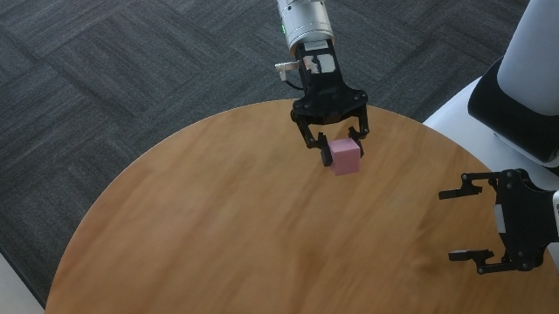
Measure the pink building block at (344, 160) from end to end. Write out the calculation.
Physical size ≈ 4.1 cm
Edges: (341, 139), (347, 174)
Size in the image = √((347 - 341)² + (174 - 139)²) = 36 px
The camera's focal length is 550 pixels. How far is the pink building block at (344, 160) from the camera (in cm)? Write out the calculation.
Depth = focal length × physical size / size in the image = 550 × 4.1 / 36 = 62.6 cm
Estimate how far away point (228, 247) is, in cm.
67.5
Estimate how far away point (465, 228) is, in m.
0.665
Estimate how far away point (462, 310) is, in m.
0.607
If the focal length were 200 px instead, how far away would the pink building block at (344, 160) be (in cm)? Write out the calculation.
Depth = focal length × physical size / size in the image = 200 × 4.1 / 36 = 22.8 cm
